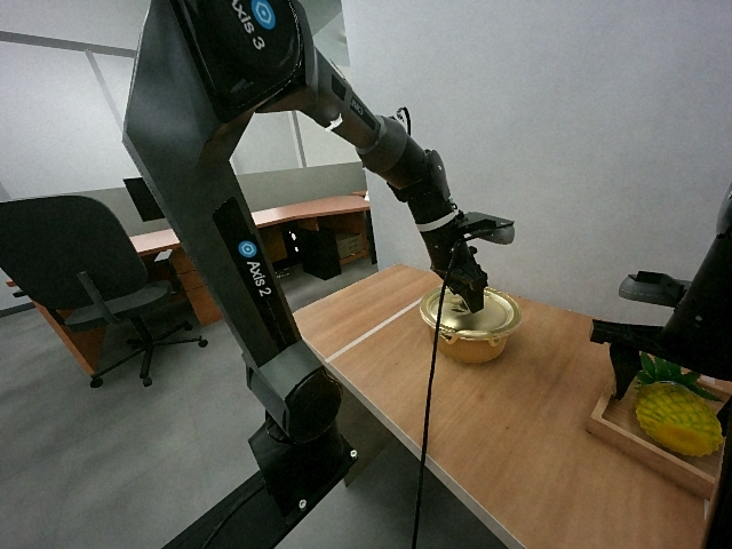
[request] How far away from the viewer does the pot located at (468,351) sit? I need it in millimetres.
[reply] 400 mm or so.
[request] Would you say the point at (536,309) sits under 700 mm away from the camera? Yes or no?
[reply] yes
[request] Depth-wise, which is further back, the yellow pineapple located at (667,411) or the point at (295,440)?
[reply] The yellow pineapple located at (667,411) is farther.
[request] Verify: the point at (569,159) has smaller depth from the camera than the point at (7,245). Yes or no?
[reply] yes
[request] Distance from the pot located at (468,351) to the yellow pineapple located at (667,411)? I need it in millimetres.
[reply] Just about 206 mm.
